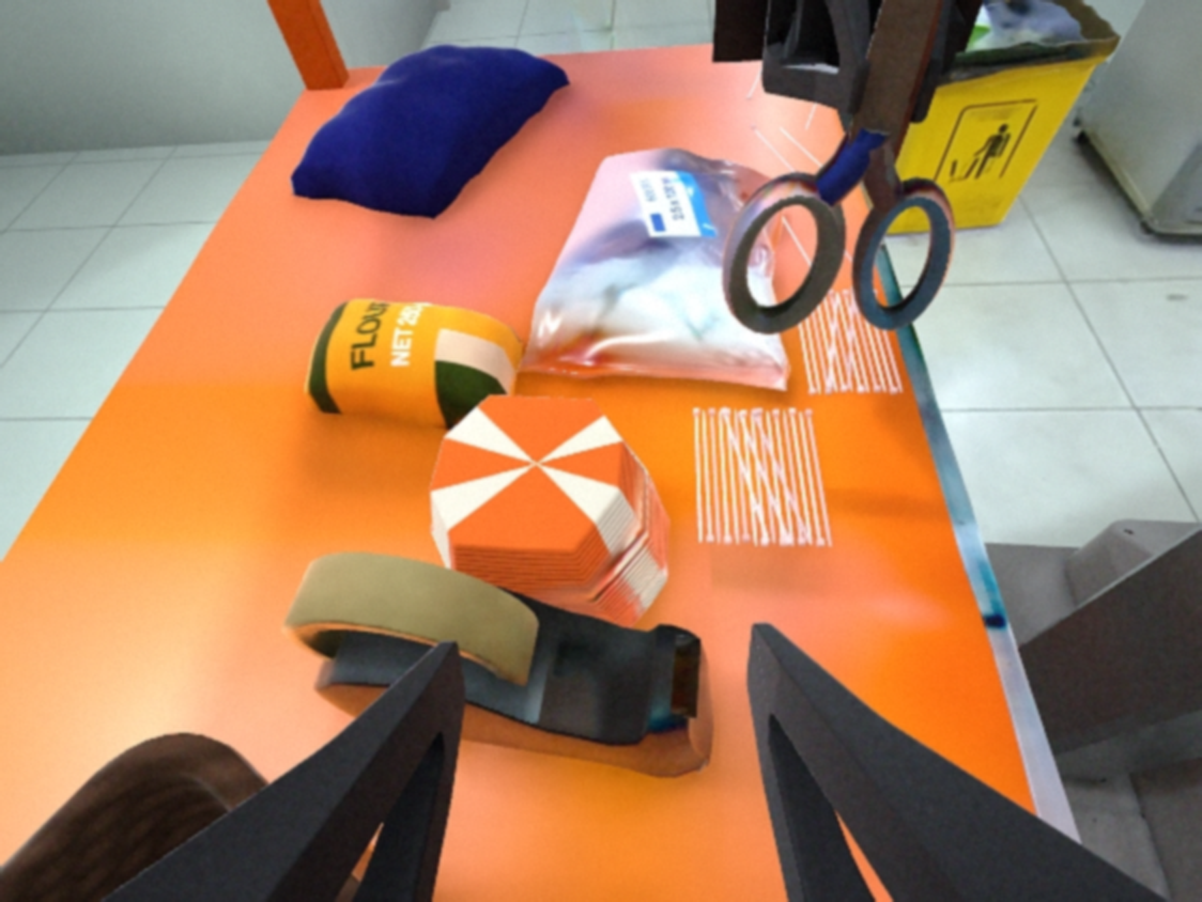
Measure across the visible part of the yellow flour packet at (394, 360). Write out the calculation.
Physical span ≈ 14.1 cm
Opposite edges: (313, 349), (516, 377)
Apparent span = √((516 - 313)² + (377 - 349)²) = 205 px
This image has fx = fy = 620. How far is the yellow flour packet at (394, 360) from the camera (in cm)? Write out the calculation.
Distance from the camera = focal length × physical span / apparent span = 620 × 14.1 / 205 = 42.6 cm
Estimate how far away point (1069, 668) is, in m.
0.63
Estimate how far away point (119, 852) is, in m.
0.19
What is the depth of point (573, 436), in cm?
30.2
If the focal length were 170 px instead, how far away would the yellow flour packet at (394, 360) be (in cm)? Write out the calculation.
Distance from the camera = focal length × physical span / apparent span = 170 × 14.1 / 205 = 11.7 cm
